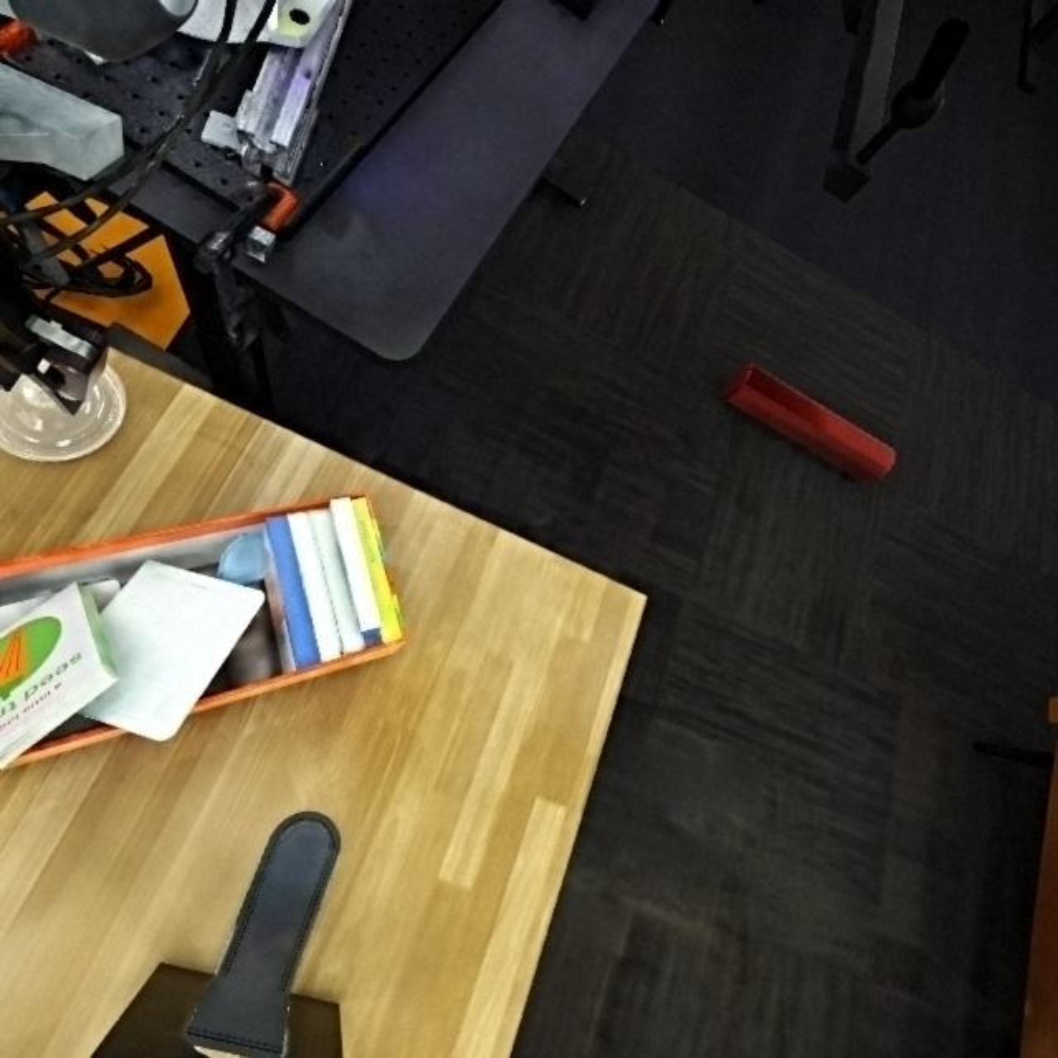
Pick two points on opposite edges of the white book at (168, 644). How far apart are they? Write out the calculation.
Physical span ~ 10.5 cm
Opposite edges: (139, 733), (193, 572)
Span in the image = sqrt((193 - 139)**2 + (733 - 572)**2) = 170 px
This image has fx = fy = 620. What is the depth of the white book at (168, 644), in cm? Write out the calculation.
Distance = focal length * physical span / span in the image = 620 * 10.5 / 170 = 38.3 cm
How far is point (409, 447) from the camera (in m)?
1.33
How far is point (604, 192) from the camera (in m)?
1.69
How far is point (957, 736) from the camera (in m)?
1.54
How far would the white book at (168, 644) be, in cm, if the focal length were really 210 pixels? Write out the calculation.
Distance = focal length * physical span / span in the image = 210 * 10.5 / 170 = 13.0 cm
